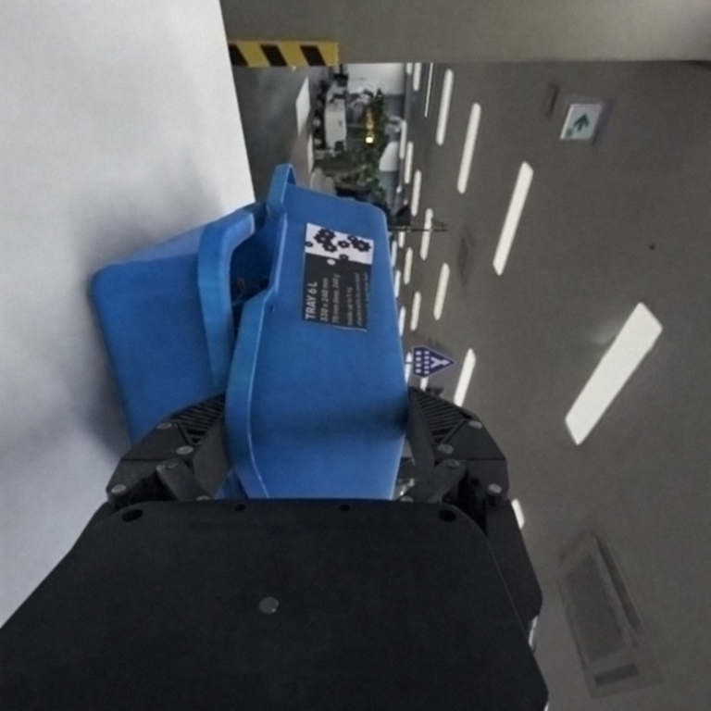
Prompt: Would you say the point at <305, 195> or the point at <188, 351> is farther from the camera?
Response: the point at <305, 195>

Prompt: The blue bin at <304, 372> is how far from the camera?
Response: 18.6 centimeters

Prompt: Estimate, in the real 3D scene, the distance from the point at <96, 602> to the blue bin at <304, 372>.
Response: 12.7 centimeters

Prompt: If you stretched a string from the point at <148, 342> straight to the point at <373, 495>, how long would it be?
Response: 15.8 centimeters

Prompt: Given the point at <96, 602> and the point at <125, 124>, return the one farther from the camera.
Response: the point at <125, 124>

